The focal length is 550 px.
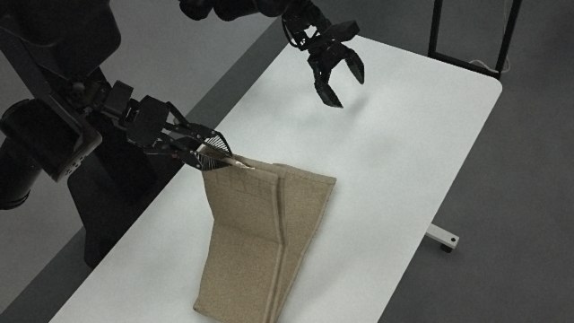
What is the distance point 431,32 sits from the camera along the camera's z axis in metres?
2.476

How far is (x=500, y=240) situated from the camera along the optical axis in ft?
6.601

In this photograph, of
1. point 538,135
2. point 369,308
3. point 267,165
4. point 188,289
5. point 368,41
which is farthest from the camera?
point 538,135

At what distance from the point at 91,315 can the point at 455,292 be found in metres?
1.255

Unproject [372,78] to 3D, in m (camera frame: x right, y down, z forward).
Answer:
(0.231, -0.224, 1.483)

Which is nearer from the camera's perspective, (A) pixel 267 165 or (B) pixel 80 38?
(A) pixel 267 165

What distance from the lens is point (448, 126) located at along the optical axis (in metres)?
1.355

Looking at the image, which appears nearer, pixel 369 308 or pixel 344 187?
pixel 369 308

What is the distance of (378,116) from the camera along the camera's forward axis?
1.402 metres

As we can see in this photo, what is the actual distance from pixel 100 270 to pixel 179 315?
0.225 meters

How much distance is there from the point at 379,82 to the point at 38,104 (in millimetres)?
901

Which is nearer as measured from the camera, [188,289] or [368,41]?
[188,289]

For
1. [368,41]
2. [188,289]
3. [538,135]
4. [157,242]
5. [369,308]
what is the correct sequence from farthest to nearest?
[538,135], [368,41], [157,242], [188,289], [369,308]

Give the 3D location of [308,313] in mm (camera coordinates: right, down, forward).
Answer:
(45, 308, 1113)

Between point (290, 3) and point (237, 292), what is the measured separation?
0.653m

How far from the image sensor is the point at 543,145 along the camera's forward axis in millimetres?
2235

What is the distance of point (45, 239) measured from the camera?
7.340 feet

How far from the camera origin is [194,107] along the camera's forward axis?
258.3cm

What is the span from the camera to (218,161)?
36.11 inches

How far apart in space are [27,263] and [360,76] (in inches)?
61.71

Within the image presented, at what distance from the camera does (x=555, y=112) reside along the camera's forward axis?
2.328m

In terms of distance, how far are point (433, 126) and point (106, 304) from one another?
866 millimetres

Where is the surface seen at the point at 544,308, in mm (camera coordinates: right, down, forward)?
(866, 493, 1848)
